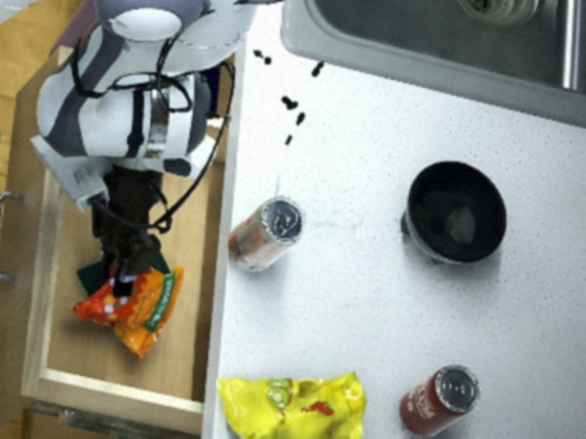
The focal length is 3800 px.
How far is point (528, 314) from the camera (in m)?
4.411
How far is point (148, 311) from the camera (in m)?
4.305
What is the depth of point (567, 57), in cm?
470.4
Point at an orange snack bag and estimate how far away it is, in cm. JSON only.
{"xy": [151, 314], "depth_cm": 431.2}
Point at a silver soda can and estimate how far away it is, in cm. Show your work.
Pixel: (273, 218)
Edges: (250, 214), (283, 253)
Apparent span = √((283 - 250)² + (253 - 214)²) = 51 px
Physical span ≈ 5.7 cm
Distance = focal length · physical span / apparent span = 3800 · 5.7 / 51 = 424.7 cm
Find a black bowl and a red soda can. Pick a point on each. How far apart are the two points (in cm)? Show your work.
Black bowl: pixel (466, 207), depth ≈ 440.4 cm
Red soda can: pixel (428, 403), depth ≈ 423.1 cm
Gap in the image plane ≈ 22.4 cm
Depth gap = 440.4 - 423.1 = 17.3 cm
Distance = √(gap in the image plane² + depth gap²) = √(22.4² + 17.3²) = 28.3 cm
